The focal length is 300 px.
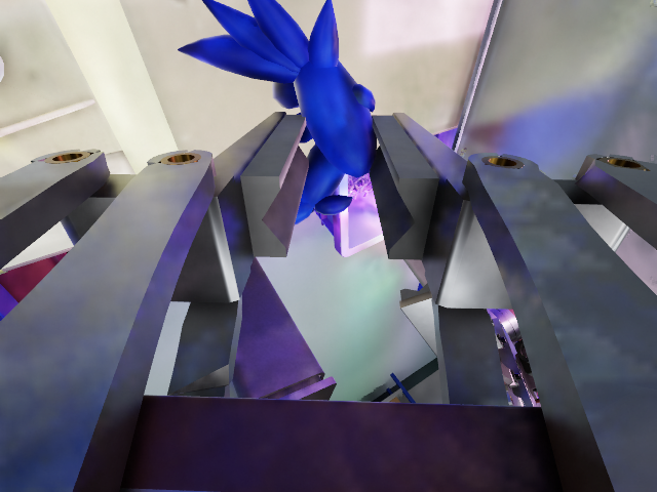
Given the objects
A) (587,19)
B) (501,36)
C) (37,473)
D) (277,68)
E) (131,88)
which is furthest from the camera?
(501,36)

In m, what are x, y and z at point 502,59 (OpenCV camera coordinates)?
(0.141, -0.151, 0.245)

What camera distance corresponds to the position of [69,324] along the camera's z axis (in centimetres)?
2.0

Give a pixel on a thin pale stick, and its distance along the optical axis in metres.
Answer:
(39, 119), 0.138 metres

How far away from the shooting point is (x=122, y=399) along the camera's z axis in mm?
17

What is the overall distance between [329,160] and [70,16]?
0.13m

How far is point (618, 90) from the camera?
0.19m

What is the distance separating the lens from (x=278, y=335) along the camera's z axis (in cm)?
60.1

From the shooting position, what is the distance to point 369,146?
0.10 m

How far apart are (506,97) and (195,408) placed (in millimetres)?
310

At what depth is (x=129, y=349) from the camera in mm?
19

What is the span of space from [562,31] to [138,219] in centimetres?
28.6

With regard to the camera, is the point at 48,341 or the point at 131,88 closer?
the point at 48,341

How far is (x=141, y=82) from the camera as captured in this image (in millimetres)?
152

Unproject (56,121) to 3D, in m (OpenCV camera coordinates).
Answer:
(-0.129, -0.059, 0.144)

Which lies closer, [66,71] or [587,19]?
[66,71]

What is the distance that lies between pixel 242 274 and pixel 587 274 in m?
0.05

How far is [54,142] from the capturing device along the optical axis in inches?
5.85
